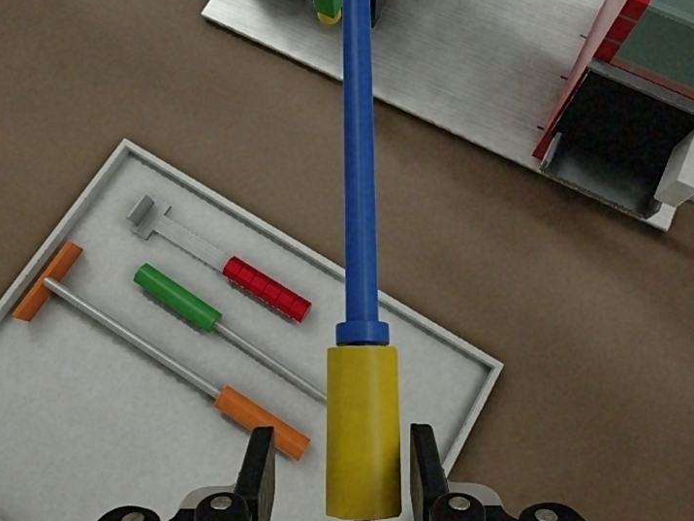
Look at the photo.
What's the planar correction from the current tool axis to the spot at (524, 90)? The move is 5.0 inches right and 4.1 inches up.
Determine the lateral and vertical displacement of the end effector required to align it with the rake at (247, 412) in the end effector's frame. The sideways and vertical offset from the gripper's axis to the rake at (247, 412) is 2.3 inches left and 3.3 inches down.
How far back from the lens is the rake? I'd estimate 16.3 inches.
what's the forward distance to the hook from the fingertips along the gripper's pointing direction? Close to 9.0 inches.
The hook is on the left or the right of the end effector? Should be left.
